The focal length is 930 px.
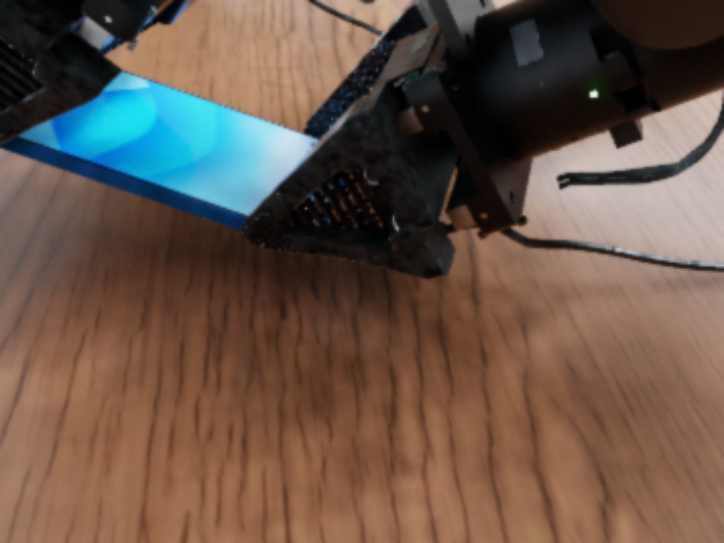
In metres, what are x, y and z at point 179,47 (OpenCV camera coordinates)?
(-0.113, -0.140, 0.586)

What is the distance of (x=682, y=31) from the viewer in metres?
0.265

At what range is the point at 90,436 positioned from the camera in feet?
1.014

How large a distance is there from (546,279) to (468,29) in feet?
0.385

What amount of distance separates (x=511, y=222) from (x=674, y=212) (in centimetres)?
15.1

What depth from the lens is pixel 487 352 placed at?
35.0cm

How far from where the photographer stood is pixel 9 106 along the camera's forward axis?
14.02 inches

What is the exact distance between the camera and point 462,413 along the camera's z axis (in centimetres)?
32.2

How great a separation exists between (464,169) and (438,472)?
0.385ft

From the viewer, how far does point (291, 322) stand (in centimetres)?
36.2

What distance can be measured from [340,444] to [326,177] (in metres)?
0.091

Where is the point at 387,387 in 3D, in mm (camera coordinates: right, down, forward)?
(9, 42, 332)

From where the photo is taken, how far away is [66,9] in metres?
0.322

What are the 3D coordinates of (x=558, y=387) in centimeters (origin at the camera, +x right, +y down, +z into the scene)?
(7.2, 4.2, 33.5)

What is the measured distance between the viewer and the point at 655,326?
1.202ft

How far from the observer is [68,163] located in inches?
14.56

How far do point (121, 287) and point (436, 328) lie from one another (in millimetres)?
127
